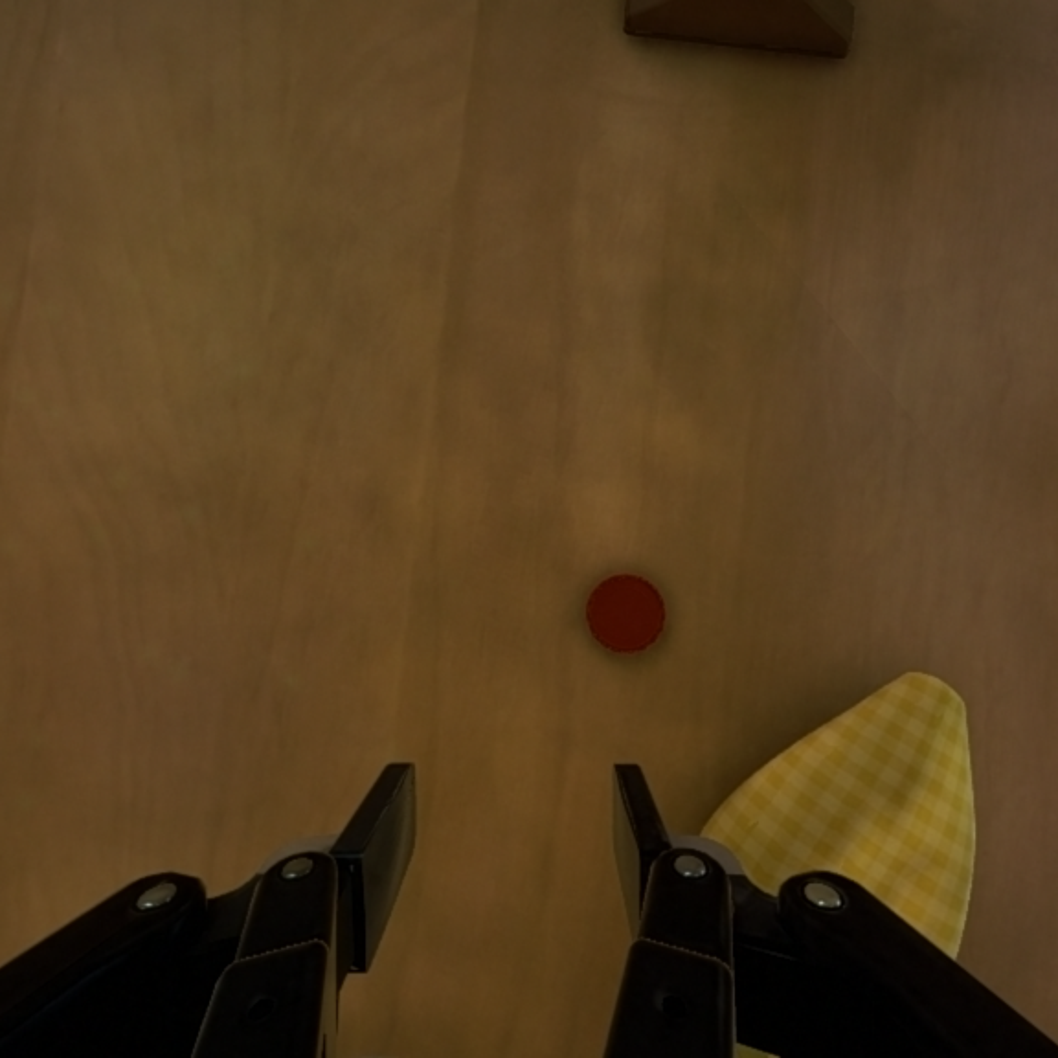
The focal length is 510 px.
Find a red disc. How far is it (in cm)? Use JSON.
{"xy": [618, 605], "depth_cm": 20.2}
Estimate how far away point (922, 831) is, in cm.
16.1
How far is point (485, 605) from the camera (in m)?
0.205
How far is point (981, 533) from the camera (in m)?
0.211
